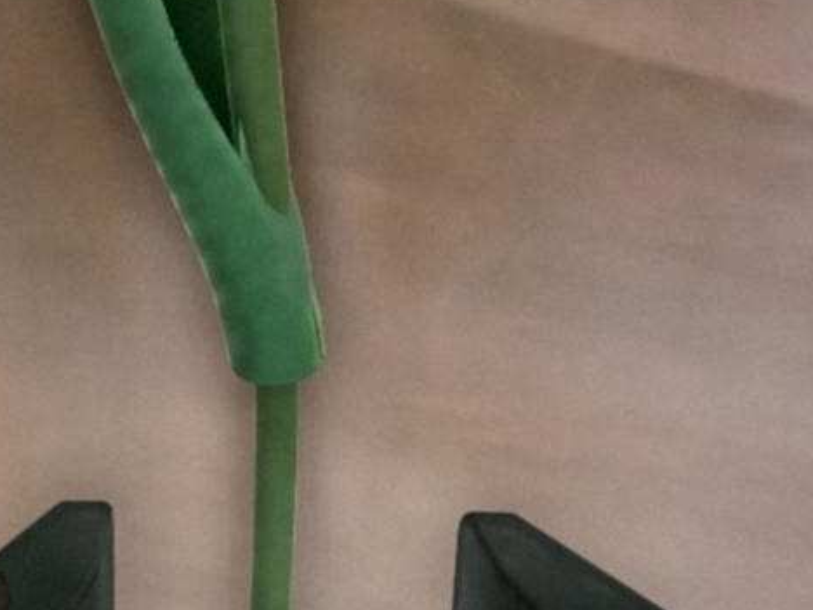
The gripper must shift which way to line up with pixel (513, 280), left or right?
right
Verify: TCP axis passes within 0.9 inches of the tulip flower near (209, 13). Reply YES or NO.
NO.
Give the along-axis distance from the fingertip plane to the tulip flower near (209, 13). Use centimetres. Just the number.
0.8
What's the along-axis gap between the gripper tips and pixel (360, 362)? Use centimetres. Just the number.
2.4
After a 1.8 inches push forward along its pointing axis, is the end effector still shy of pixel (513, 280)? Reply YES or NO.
NO.
